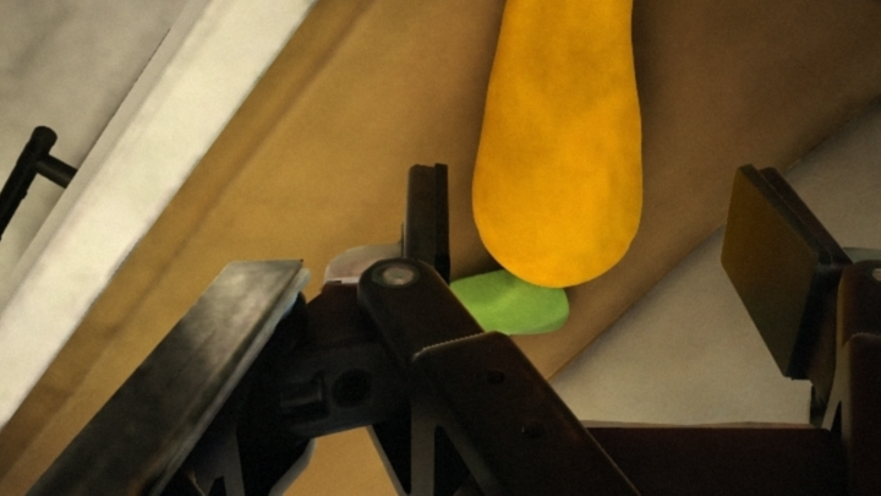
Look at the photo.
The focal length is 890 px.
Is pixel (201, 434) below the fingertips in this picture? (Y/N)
Y
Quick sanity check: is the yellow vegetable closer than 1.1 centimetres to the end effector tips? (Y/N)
N
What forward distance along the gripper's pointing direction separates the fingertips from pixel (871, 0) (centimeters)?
6.2 centimetres
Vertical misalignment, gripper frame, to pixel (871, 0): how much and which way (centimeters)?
up 2.3 centimetres
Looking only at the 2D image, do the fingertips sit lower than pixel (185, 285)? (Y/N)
N
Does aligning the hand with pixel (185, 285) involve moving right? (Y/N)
N
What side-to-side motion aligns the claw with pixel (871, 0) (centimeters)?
right 7.7 centimetres
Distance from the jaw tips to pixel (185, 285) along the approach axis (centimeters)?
5.7 centimetres
